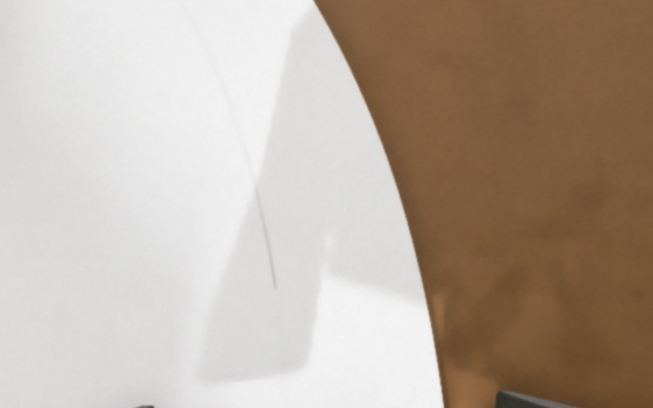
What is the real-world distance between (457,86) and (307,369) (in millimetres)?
86

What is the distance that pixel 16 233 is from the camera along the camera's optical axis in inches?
6.28

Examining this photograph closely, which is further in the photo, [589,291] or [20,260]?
[20,260]

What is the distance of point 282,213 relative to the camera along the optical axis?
5.69 inches

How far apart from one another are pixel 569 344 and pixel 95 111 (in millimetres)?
150

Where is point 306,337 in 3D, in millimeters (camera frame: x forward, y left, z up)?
(135, 5, -34)

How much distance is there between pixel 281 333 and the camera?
136 millimetres

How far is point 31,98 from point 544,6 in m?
0.163

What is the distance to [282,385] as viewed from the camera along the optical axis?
0.132 m

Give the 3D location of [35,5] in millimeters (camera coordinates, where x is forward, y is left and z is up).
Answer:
(184, 106, 72)

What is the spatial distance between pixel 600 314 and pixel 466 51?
7.6cm

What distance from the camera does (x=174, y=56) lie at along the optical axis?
0.544 feet

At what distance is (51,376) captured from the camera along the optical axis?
5.69 inches

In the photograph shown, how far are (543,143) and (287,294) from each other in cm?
7.7

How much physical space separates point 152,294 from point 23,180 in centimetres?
6.2

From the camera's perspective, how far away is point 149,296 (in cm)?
14.5

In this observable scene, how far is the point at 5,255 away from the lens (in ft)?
0.519

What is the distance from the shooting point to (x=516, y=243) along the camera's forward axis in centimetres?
13.5

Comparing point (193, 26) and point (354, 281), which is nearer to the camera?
point (354, 281)

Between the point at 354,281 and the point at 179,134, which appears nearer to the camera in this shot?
the point at 354,281

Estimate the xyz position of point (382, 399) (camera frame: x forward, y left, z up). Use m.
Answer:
(0.127, -0.013, -0.046)
